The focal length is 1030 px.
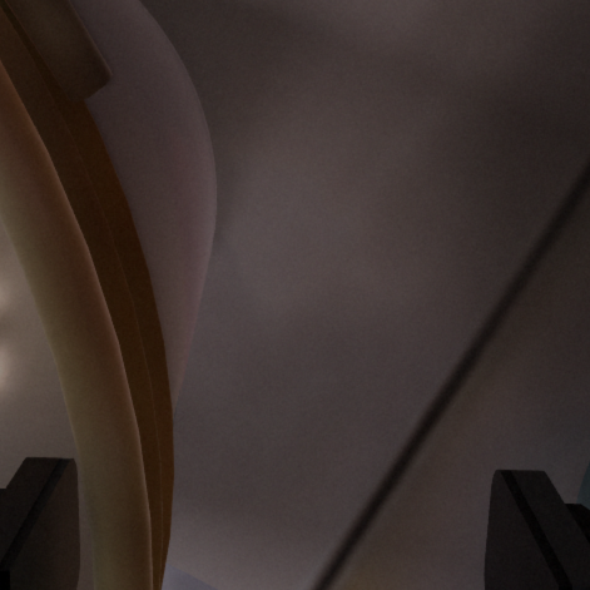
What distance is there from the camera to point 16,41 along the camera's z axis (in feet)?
0.493

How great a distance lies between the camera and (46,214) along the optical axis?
0.129 m

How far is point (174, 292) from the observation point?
0.844 ft

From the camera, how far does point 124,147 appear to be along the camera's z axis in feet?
0.746

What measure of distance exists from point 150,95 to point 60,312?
7.45 inches

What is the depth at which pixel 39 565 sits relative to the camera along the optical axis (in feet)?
0.427

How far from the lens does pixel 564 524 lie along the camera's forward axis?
132 mm

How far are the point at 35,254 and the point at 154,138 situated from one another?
6.20 inches

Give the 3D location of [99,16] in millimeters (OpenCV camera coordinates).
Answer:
(-55, -78, 290)

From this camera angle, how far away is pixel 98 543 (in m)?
0.140

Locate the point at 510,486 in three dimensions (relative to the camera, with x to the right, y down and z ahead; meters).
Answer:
(0.030, 0.027, 0.143)

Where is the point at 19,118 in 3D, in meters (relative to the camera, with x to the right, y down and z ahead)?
(-0.034, -0.022, 0.128)

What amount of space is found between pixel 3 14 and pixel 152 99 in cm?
16.0

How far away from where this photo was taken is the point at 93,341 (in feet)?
0.437

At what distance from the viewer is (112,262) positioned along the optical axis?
0.520ft
